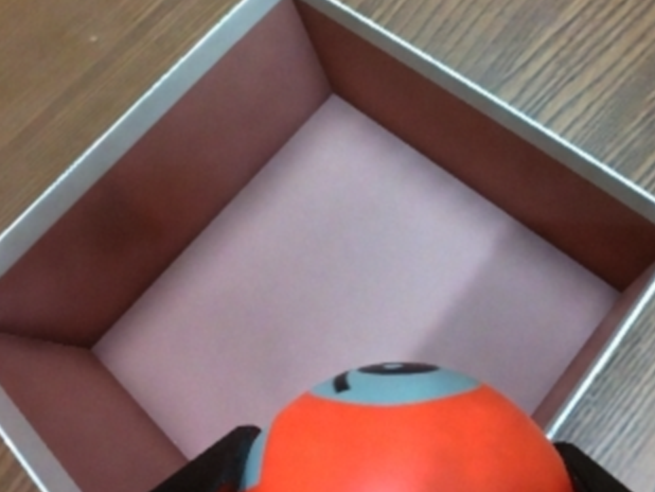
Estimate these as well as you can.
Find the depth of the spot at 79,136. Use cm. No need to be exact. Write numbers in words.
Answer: thirty-five centimetres
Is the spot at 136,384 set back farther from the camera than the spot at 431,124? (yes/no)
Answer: yes
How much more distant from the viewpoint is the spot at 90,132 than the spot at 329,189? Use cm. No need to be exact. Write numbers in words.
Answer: six centimetres
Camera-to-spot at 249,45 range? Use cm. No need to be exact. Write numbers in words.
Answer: twenty-four centimetres
